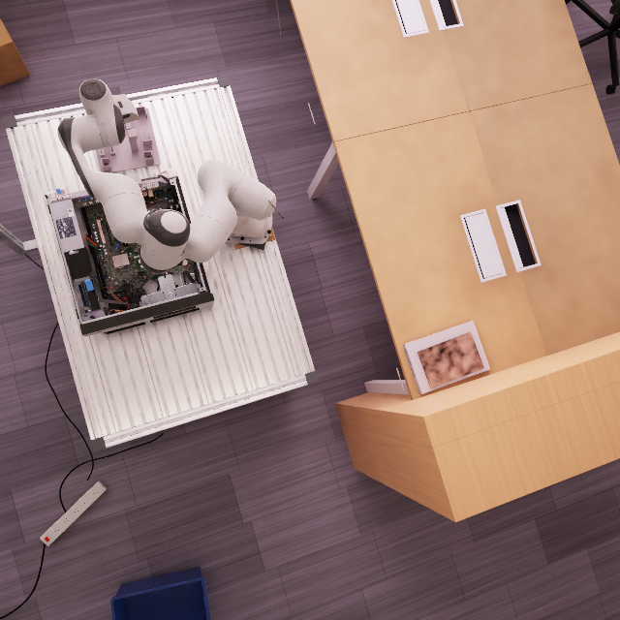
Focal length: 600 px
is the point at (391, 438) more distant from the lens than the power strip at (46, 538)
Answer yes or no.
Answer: No
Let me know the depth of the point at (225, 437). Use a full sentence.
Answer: The distance from the camera to the point at (225, 437) comes out to 2.90 metres.
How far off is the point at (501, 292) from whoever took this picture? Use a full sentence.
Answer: The camera is separated from the point at (501, 292) by 2.42 metres.
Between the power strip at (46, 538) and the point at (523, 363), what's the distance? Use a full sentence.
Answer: The estimated distance from the point at (523, 363) to the power strip at (46, 538) is 2.20 metres.
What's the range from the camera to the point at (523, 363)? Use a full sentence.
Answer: The estimated depth of the point at (523, 363) from the camera is 2.40 metres.
